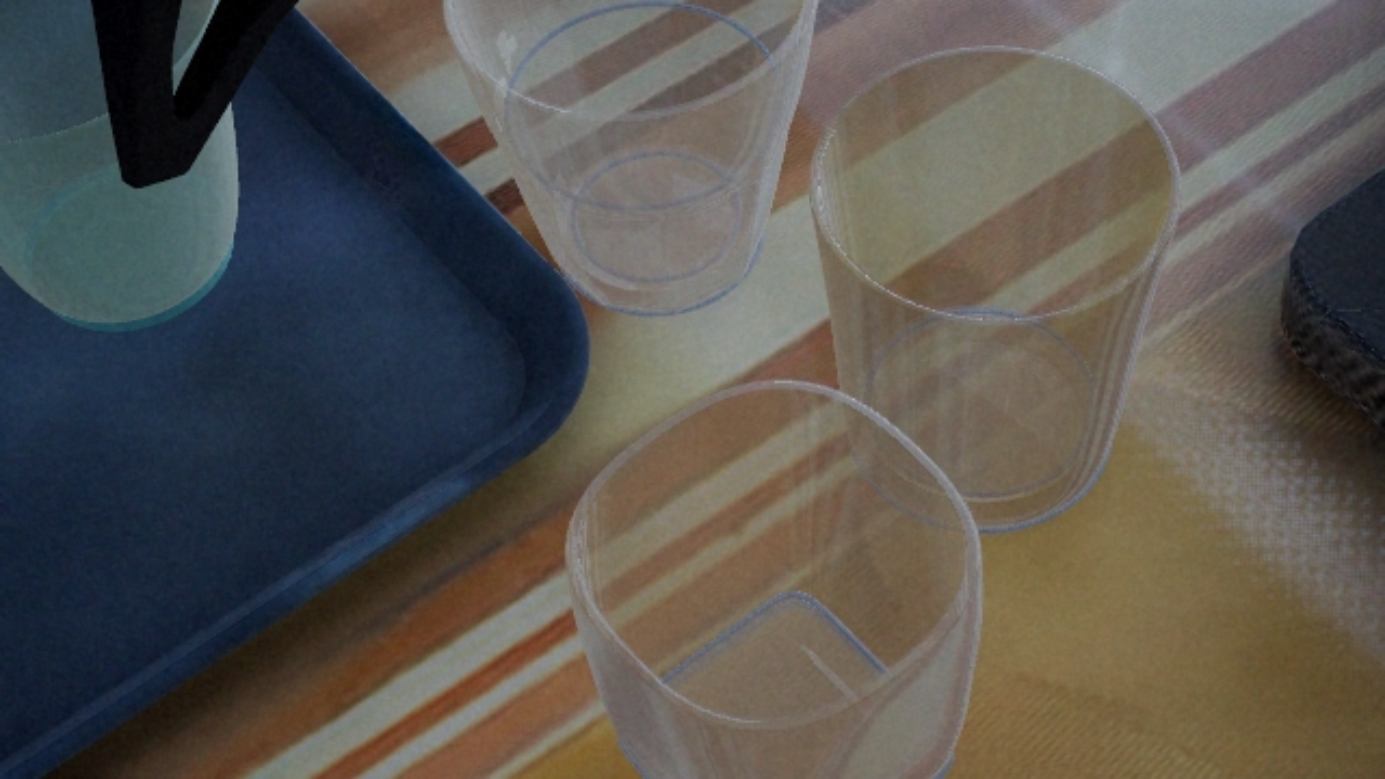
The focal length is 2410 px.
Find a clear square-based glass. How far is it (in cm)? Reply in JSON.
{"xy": [849, 570], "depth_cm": 47.2}
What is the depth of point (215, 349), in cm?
54.3
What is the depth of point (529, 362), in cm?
53.4
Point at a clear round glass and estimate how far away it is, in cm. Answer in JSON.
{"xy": [1026, 332], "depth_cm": 43.8}
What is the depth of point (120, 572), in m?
0.510
